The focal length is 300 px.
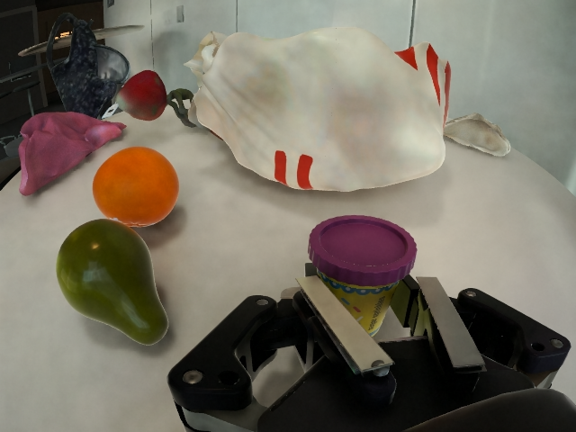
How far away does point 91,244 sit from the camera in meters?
0.132

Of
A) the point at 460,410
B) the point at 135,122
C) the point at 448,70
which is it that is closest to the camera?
the point at 460,410

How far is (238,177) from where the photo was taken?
327 millimetres

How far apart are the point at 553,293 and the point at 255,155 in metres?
0.308

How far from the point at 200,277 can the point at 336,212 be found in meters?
0.139

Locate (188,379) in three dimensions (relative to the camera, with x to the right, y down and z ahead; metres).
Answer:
(-0.027, 0.044, 0.068)

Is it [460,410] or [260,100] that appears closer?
[460,410]

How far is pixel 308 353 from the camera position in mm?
99

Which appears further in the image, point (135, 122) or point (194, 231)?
point (135, 122)

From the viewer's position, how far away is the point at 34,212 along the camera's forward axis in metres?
0.253

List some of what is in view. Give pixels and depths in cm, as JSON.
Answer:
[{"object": "white bag", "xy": [273, 95], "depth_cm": 22.7}, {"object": "orange", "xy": [150, 189], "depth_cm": 20.5}, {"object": "green fruit", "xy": [89, 261], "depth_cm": 12.8}, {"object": "pink cloth", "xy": [52, 145], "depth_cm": 29.6}]

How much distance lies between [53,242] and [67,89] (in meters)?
1.172

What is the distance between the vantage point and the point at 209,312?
0.175 meters

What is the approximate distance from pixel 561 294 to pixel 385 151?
21.4 cm

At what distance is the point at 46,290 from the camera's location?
0.558 feet

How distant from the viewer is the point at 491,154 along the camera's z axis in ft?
1.549

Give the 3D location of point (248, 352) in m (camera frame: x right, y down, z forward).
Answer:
(-0.014, 0.047, 0.095)

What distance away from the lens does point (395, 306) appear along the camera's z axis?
0.471ft
